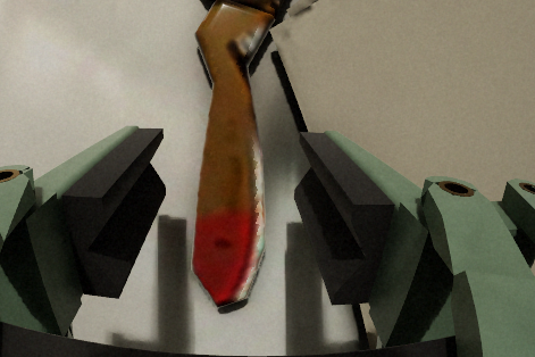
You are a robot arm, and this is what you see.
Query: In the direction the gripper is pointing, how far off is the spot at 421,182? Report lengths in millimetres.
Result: 24 millimetres
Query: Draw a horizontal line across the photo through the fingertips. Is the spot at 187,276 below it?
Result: Yes
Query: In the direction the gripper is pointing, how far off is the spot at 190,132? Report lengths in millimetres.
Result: 38 millimetres
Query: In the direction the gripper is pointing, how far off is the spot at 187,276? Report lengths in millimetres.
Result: 18 millimetres
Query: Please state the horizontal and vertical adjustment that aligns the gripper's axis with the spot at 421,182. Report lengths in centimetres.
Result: 8.2 centimetres to the right, 1.6 centimetres down
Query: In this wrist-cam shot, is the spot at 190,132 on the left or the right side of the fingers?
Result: Left
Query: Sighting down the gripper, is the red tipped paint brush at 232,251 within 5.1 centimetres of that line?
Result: Yes
